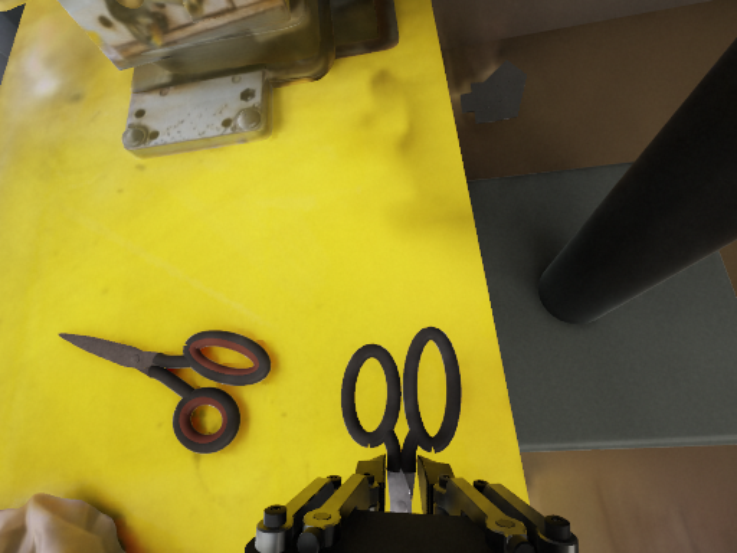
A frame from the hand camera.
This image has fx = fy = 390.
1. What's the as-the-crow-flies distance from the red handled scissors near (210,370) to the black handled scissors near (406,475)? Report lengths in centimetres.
16.6 cm.
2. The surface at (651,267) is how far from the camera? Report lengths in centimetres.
46.8 cm.
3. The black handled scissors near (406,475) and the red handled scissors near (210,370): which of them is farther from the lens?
The red handled scissors.
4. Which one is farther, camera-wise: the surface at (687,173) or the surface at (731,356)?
The surface at (731,356).
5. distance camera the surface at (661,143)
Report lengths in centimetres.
37.2 cm.
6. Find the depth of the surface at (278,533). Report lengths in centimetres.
10.5 cm.
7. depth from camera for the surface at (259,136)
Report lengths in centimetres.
36.7 cm.
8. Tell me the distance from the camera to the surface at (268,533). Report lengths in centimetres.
10.5 cm.
